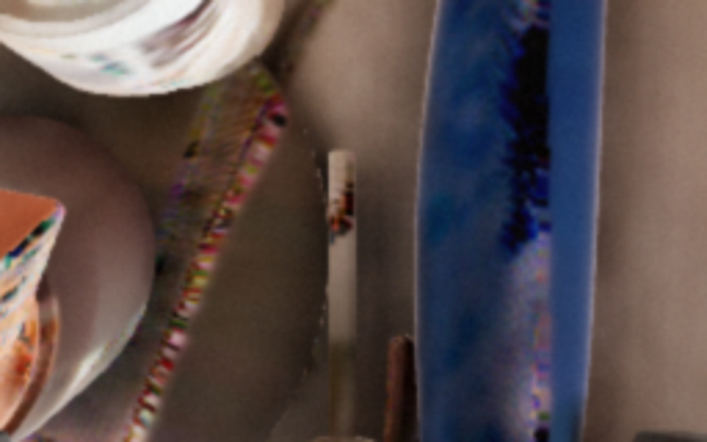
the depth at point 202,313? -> 145 millimetres.
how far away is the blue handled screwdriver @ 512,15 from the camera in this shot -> 130 millimetres.
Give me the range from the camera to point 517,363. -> 121 millimetres.
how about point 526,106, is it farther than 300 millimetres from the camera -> No.
